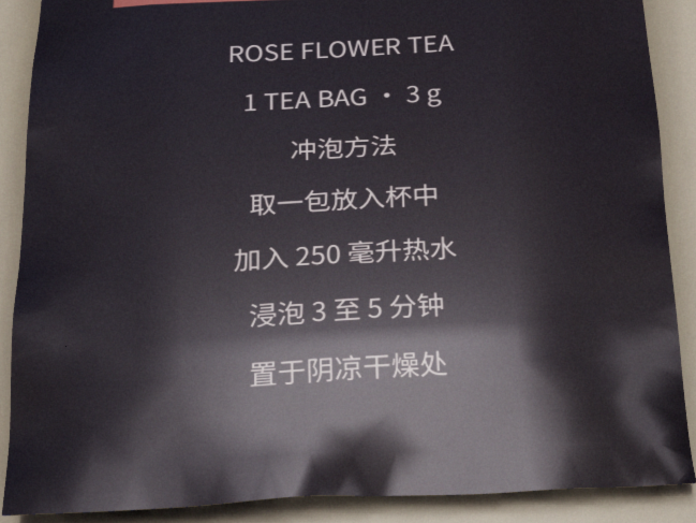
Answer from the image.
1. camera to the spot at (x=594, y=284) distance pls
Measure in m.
About 0.186 m
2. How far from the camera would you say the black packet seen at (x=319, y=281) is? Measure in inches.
About 7.4 in
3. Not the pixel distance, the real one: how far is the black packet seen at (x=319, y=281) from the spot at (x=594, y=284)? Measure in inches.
About 1.3 in
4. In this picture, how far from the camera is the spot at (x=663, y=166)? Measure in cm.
About 20.0 cm
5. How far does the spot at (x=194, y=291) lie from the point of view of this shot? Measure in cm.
About 18.8 cm
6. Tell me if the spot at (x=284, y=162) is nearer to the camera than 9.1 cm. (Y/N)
N
